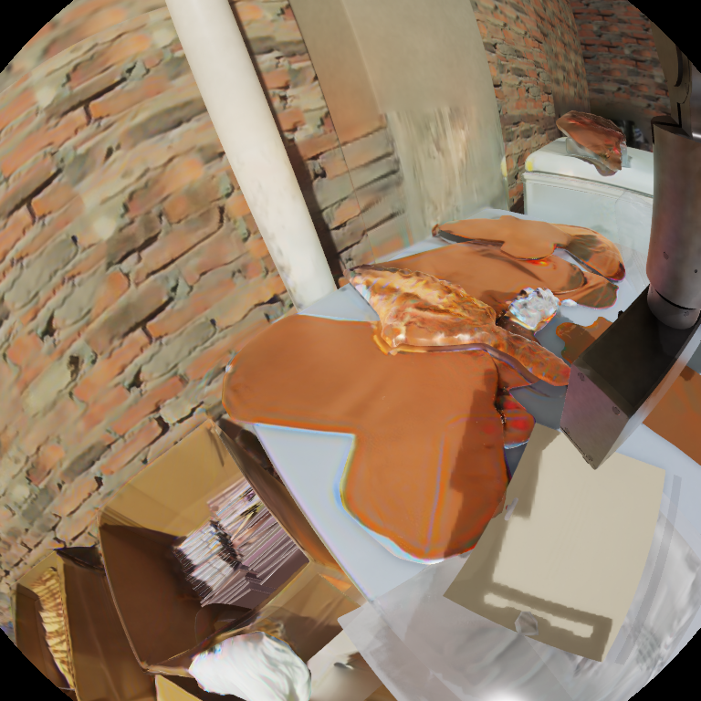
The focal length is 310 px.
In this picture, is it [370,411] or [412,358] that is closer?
[370,411]

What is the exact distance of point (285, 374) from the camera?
0.450 metres

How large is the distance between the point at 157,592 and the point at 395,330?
788 millimetres

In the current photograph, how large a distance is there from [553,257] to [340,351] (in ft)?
1.407

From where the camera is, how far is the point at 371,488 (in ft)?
0.944

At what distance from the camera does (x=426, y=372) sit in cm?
37.6

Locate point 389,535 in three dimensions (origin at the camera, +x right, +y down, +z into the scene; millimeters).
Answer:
(36, 170, 247)

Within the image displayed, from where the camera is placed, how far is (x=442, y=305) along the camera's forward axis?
1.371 feet

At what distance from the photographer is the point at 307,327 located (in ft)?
1.725

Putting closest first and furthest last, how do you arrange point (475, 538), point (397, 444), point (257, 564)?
point (475, 538)
point (397, 444)
point (257, 564)

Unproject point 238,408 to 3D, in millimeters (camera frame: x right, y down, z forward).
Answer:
(-166, 86, 431)

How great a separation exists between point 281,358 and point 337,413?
156 mm

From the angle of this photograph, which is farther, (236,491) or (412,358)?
(236,491)

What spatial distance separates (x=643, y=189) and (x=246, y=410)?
0.918 m

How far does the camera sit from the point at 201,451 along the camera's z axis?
0.654m

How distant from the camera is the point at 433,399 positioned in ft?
1.132

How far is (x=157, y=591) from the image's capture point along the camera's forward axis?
18.35 inches
